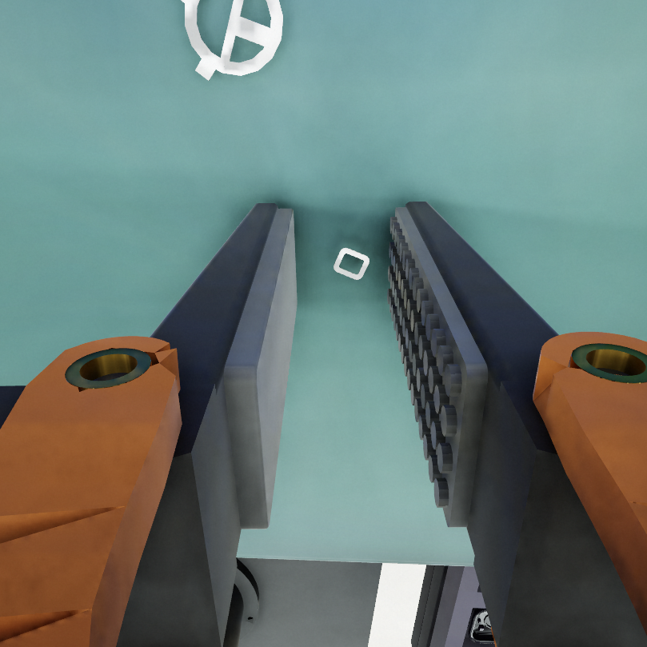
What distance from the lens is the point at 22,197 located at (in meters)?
0.111

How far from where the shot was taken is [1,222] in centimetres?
11.3

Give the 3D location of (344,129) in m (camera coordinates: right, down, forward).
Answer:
(0.004, -0.036, 0.106)

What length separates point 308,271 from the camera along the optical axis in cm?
11.8

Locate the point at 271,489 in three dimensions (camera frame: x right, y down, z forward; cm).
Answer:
(-0.6, 1.9, 6.3)

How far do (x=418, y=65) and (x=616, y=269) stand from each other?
0.059m

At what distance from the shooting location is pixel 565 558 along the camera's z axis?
0.042 meters

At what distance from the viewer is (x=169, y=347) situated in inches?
1.77

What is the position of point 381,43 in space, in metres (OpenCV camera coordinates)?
(0.010, -0.049, 0.100)

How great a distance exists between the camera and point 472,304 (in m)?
0.063

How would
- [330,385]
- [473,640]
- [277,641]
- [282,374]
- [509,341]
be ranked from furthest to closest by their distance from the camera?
[277,641], [473,640], [330,385], [282,374], [509,341]

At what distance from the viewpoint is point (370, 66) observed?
101mm

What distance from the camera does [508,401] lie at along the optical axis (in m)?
0.046

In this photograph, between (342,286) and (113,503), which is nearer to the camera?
(113,503)

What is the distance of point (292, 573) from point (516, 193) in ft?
2.013

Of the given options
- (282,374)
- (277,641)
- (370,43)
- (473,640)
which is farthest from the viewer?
(277,641)

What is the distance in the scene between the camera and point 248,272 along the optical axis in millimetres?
73

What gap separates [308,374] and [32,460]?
0.097 meters

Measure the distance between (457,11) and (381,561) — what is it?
13.3 centimetres

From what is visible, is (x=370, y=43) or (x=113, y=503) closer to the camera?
(x=113, y=503)

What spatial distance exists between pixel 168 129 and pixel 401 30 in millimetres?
45

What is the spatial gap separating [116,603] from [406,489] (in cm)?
12.5

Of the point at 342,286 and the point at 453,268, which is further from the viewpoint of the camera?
the point at 342,286
